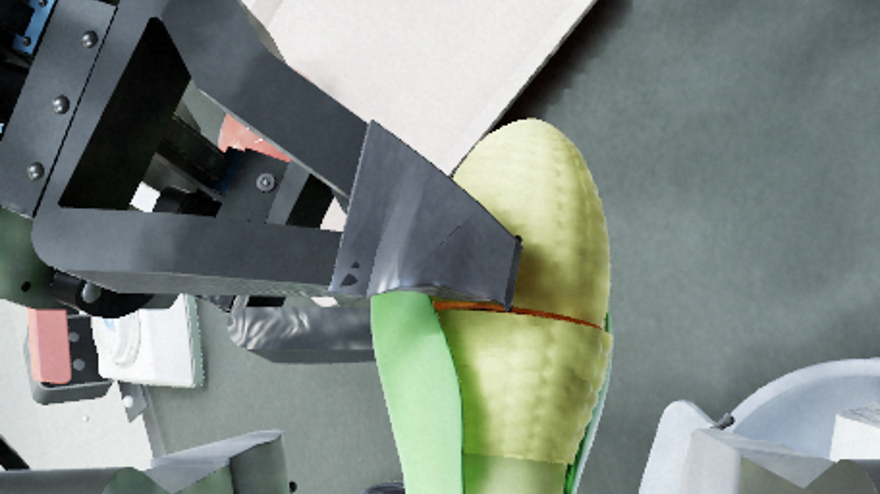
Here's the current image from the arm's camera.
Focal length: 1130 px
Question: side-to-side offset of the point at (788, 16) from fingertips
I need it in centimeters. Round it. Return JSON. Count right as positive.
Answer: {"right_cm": 9}

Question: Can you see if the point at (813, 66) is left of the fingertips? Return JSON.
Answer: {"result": false}

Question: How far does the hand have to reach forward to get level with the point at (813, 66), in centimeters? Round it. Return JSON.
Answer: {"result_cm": 17}

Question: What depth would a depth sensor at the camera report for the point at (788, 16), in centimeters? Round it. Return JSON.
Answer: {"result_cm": 33}

